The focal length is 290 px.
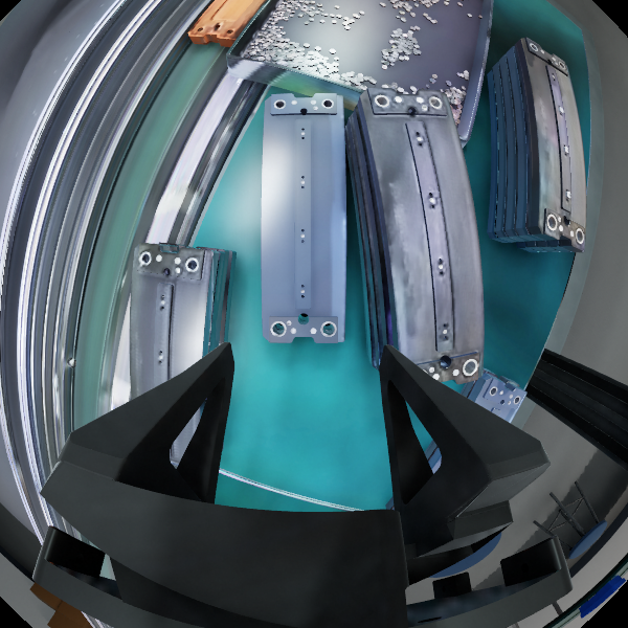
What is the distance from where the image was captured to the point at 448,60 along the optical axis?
160 mm

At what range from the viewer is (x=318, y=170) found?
166mm

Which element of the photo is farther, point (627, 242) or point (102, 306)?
point (627, 242)

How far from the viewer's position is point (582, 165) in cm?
12.4

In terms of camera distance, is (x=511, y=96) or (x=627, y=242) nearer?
(x=511, y=96)

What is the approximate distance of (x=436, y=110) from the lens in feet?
0.395

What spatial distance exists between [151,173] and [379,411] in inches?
10.56

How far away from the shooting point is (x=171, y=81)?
174mm

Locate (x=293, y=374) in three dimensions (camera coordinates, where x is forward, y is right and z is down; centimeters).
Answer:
(21.4, -1.5, 4.5)

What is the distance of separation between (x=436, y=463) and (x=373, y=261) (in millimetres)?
174

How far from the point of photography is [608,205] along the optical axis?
2.877 feet

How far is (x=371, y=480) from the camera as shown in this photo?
0.768 ft

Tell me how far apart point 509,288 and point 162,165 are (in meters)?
0.300

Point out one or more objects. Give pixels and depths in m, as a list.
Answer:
- grey plate (396, 122): 0.124 m
- parts tray (451, 43): 0.156 m

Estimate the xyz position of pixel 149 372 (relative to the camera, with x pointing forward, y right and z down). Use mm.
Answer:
(161, -105, 37)

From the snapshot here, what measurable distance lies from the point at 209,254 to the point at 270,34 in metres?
0.197

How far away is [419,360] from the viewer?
0.147 metres

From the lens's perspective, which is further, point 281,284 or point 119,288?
point 119,288
